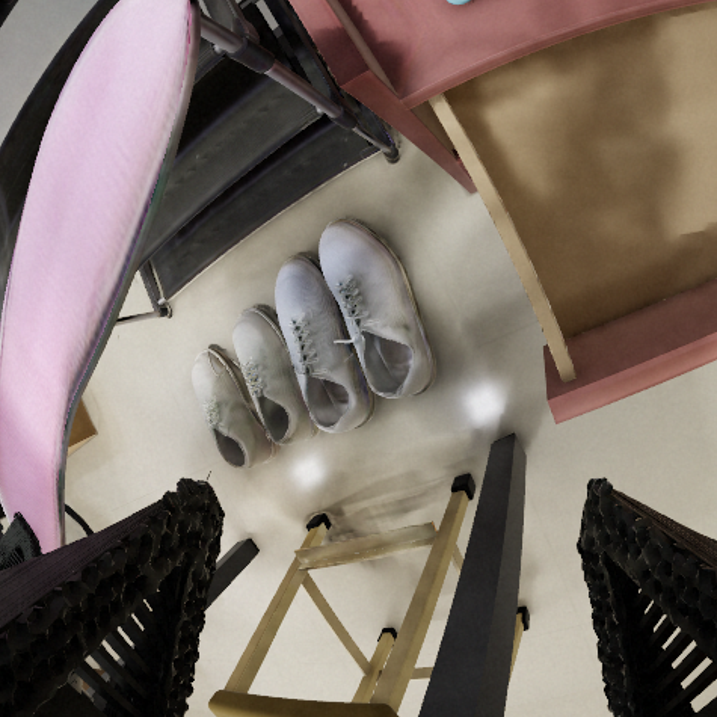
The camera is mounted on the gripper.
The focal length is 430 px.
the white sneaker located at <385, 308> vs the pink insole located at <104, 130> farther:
The white sneaker.
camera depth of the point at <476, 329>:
24.5 inches.
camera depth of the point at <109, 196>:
3.9 inches.
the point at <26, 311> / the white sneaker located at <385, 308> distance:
19.4 inches.
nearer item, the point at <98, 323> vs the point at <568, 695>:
The point at <98, 323>.
